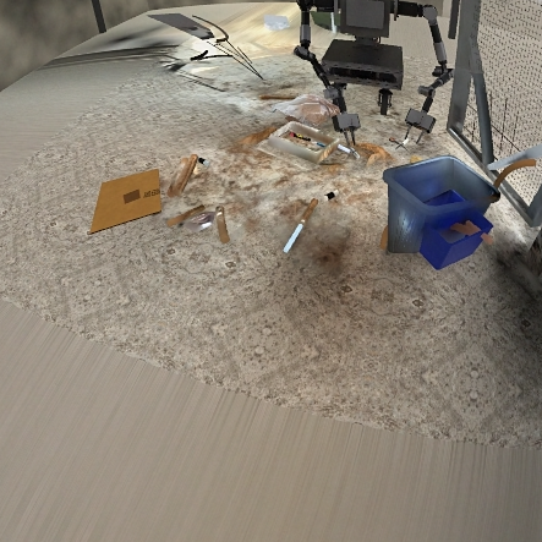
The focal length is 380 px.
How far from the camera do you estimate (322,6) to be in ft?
6.145

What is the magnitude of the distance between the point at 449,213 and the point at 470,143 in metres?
0.759

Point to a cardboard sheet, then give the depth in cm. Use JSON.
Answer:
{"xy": [127, 192], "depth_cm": 183.0}

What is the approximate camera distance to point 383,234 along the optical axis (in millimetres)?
1529

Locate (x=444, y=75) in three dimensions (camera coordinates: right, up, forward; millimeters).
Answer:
(1037, 1111, 1828)

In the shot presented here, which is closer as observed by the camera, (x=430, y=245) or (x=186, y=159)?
(x=430, y=245)

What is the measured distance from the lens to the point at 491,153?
1600mm

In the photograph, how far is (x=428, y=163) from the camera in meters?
1.477

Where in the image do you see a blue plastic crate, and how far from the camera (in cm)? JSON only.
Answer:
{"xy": [437, 258], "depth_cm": 137.6}

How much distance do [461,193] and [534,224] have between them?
36.2 cm

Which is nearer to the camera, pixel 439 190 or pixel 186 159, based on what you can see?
pixel 439 190

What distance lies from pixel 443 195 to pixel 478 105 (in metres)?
0.590

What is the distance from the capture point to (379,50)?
7.004 feet

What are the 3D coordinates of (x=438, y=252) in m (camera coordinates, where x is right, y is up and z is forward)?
(0.644, 0.062, 1.350)

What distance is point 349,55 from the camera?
2.060 metres

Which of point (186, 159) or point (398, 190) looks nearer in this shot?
point (398, 190)

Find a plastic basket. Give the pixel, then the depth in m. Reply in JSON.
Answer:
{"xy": [406, 207], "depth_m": 1.380}

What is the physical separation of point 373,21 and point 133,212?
174.2 cm

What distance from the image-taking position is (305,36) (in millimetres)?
1929

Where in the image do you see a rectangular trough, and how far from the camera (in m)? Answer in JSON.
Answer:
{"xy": [274, 140], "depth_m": 2.000}

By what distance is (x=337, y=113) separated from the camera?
219.6 cm
